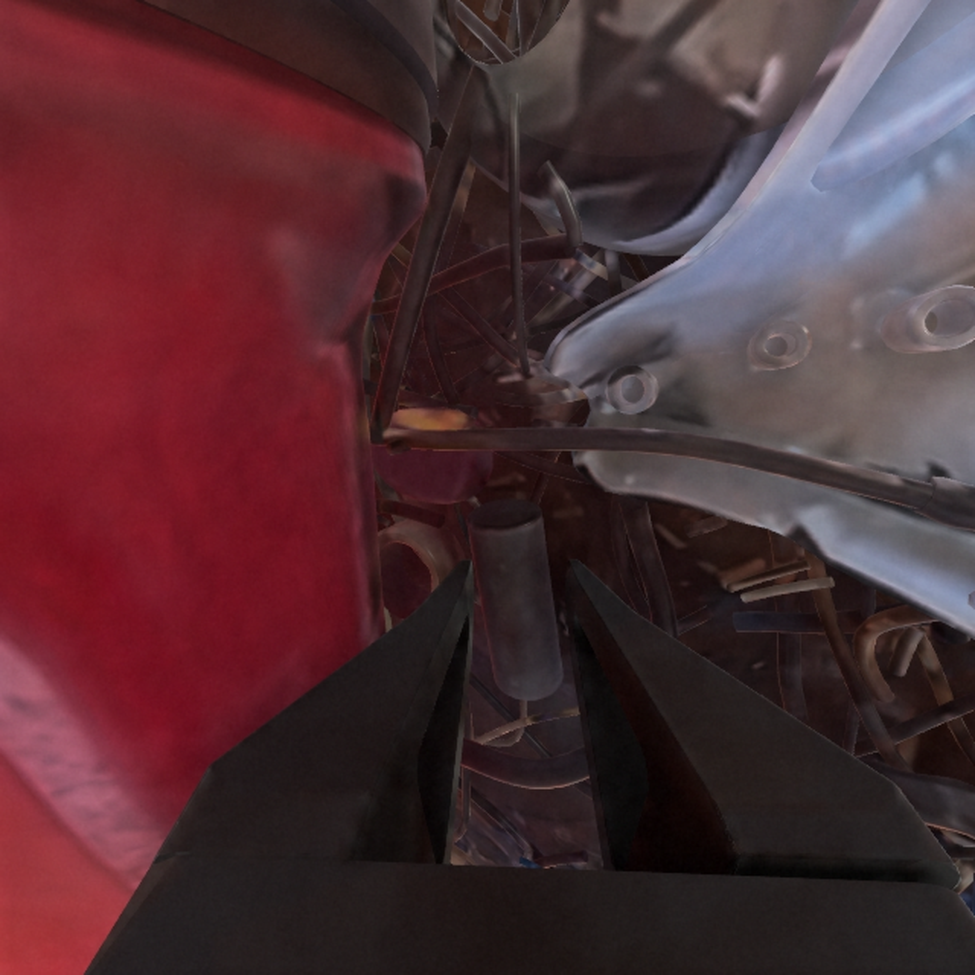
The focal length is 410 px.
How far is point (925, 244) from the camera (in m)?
0.058
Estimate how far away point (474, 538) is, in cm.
11.7
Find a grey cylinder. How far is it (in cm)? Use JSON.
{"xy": [511, 550], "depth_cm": 11.2}
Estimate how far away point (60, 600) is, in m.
0.034
